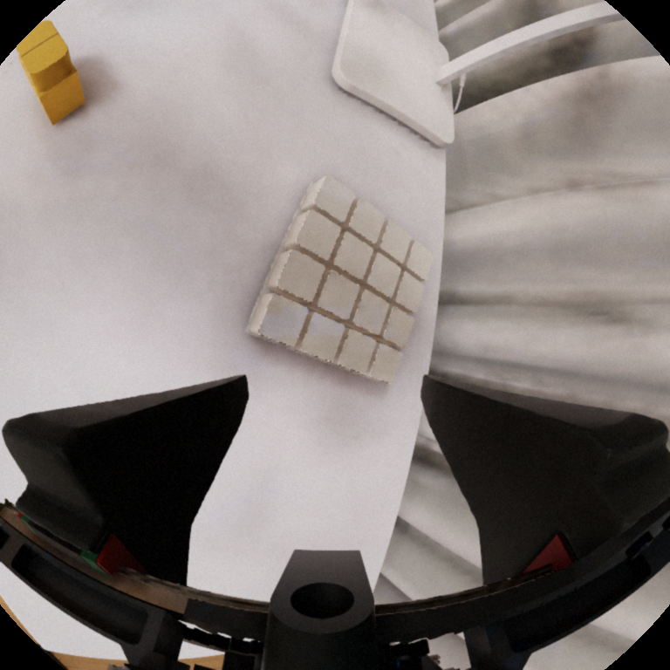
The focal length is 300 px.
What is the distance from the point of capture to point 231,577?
0.676 feet

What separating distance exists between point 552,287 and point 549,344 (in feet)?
0.341

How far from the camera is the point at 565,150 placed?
0.237 m

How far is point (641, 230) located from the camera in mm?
148

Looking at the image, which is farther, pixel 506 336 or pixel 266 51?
pixel 506 336

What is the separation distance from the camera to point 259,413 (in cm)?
21.1

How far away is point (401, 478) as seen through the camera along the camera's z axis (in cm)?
30.4

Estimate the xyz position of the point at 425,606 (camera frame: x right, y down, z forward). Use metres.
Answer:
(0.015, 0.045, 0.033)

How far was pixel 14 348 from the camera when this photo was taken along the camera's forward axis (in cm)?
11.2

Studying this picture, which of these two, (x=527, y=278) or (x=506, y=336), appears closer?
(x=506, y=336)

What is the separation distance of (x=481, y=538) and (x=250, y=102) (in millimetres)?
285

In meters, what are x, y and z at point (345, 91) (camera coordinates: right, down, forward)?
(0.010, -0.233, 0.216)

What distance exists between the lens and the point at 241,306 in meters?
0.197

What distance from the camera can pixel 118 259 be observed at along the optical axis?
5.87 inches

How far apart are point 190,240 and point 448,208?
40.8cm

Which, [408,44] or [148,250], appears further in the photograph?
[408,44]

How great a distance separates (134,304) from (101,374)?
0.169 feet
